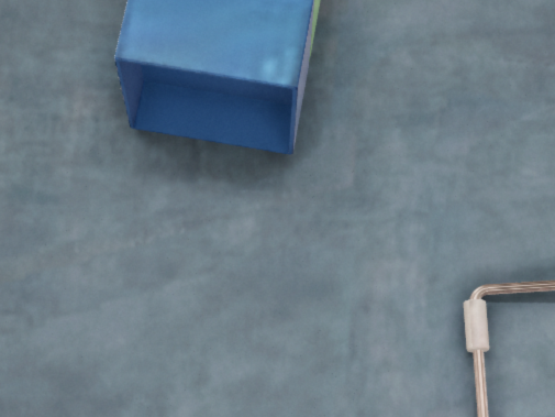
How far does the camera sit from the surface at (x=282, y=258)? ~502 mm
How far from the camera would you say the wire stand @ (x=477, y=335) is? ~485 mm
Give me the depth of the surface at (x=346, y=0). ~536 mm
